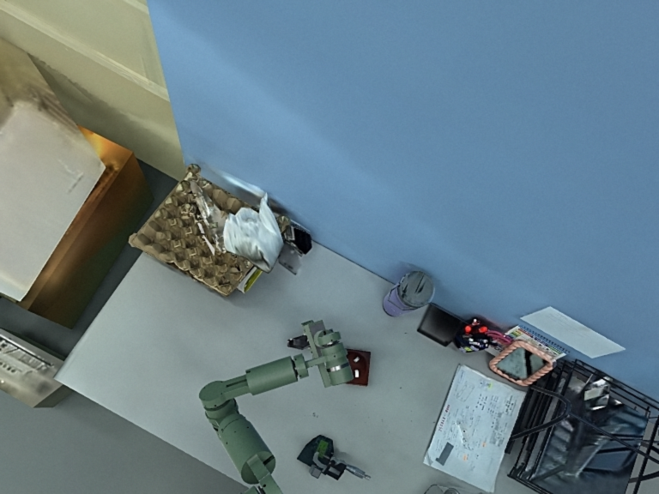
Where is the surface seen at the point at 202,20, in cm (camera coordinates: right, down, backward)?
(-22.6, -40.3, -100.7)

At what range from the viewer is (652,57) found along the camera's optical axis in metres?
0.640

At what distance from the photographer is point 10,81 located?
78.22 inches

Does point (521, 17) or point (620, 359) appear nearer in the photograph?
point (521, 17)

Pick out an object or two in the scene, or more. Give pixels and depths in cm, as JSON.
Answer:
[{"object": "black mesh tray rack", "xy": [560, 426], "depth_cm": 157.5}, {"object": "pink rope framed mirror", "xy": [513, 361], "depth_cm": 170.5}, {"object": "dark tapered device stand", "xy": [314, 457], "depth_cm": 154.4}, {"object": "crumpled white sheet", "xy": [258, 245], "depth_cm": 157.8}, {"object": "black case", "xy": [300, 241], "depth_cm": 174.8}, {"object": "paper sheet", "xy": [477, 442], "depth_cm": 170.1}]

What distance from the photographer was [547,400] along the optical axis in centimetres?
169.5

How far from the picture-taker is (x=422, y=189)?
3.838 ft

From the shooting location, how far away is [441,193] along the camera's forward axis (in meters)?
1.145

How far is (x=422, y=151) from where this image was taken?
104.1 cm

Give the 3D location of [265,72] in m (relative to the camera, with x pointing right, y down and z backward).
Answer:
(-0.119, -0.326, -1.060)

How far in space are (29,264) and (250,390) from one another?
38.13 inches

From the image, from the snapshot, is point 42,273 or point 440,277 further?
point 42,273

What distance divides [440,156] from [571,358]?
91.2 centimetres

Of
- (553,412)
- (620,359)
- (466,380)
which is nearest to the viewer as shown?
(620,359)

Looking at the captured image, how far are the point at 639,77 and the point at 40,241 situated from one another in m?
1.757

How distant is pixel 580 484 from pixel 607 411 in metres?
0.220

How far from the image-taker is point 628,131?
756 millimetres

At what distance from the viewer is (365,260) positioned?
1.737 metres
